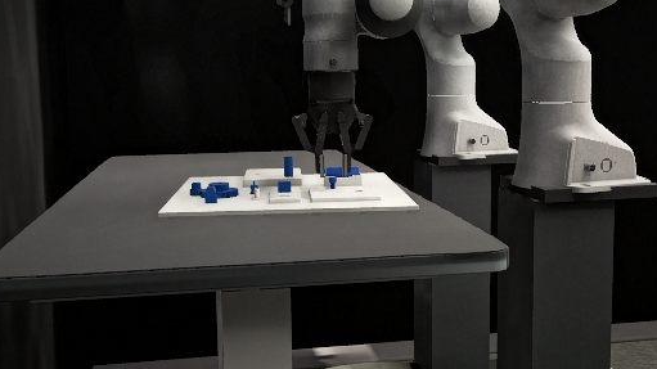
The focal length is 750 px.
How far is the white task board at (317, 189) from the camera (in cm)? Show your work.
True size ≈ 38.4 cm
Opposite edges: (174, 193), (399, 187)
Size in the image = sqrt((399 - 174)^2 + (193 - 187)^2) = 225 px
Depth = focal length * true size / size in the image = 750 * 38.4 / 225 = 128.0 cm
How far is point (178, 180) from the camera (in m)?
1.465
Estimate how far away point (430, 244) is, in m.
0.883
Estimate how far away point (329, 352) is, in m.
2.670
